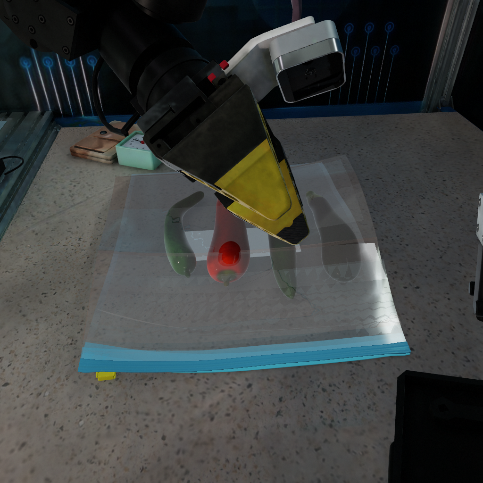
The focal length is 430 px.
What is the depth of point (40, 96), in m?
0.765
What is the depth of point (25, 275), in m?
0.439
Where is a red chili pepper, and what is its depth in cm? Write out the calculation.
Position in the image: (229, 257)
Edges: (221, 256), (240, 248)
Span in the image = √((240 - 221)² + (256 - 248)²) = 21 px
Real span ≈ 2.1 cm
Depth = focal length × real span / span in the image = 430 × 2.1 / 21 = 43.0 cm
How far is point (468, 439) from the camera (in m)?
0.102
